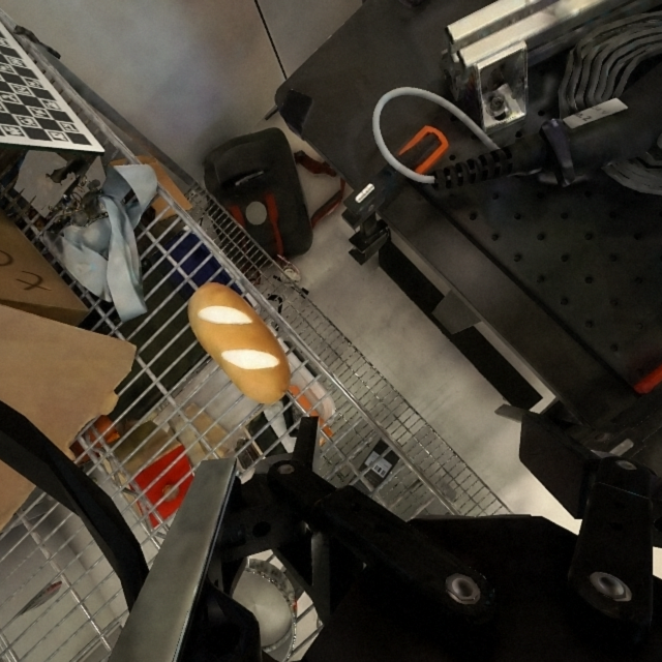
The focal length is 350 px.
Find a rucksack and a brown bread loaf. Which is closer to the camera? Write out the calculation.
Rucksack: pixel (270, 193), depth ≈ 104.9 cm
Brown bread loaf: pixel (229, 345), depth ≈ 32.5 cm
Compare the depths: 32.5 < 104.9
Answer: brown bread loaf
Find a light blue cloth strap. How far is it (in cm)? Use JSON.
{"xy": [79, 249], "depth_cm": 40.6}
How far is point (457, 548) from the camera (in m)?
0.078
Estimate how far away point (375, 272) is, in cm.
107.9
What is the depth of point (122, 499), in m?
0.391
